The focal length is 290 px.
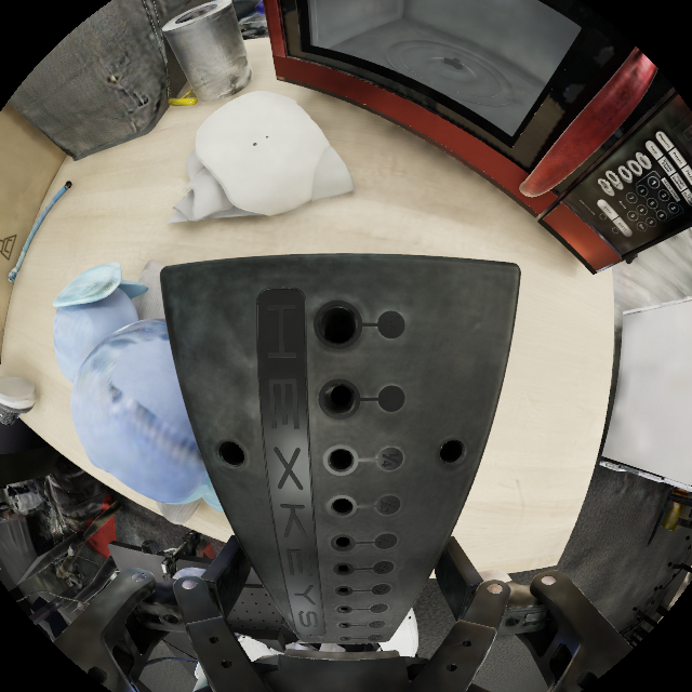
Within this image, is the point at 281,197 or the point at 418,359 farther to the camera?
the point at 281,197

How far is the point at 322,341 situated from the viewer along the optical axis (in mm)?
88

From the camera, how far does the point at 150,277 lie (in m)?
0.24

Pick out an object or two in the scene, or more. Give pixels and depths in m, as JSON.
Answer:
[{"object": "grey metal cylinder", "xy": [202, 56], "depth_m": 0.210}, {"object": "blue cord", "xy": [67, 184], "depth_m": 0.280}]

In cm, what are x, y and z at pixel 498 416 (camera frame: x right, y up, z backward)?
(15.8, -7.3, -26.2)

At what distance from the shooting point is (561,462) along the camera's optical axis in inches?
10.10

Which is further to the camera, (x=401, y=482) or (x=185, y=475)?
(x=185, y=475)

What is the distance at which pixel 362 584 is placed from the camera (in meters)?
0.09

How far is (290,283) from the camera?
87 millimetres

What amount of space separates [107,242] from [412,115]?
16.29 inches

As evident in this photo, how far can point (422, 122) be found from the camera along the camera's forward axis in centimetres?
23.5

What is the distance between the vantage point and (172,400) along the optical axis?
0.443 ft

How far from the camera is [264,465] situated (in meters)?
0.09

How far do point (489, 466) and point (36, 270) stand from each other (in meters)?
0.74

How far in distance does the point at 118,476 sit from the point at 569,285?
47.7 cm

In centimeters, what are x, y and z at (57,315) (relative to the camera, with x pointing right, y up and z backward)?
(-21.8, 2.3, -13.9)

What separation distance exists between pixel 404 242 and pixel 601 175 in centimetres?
21.4
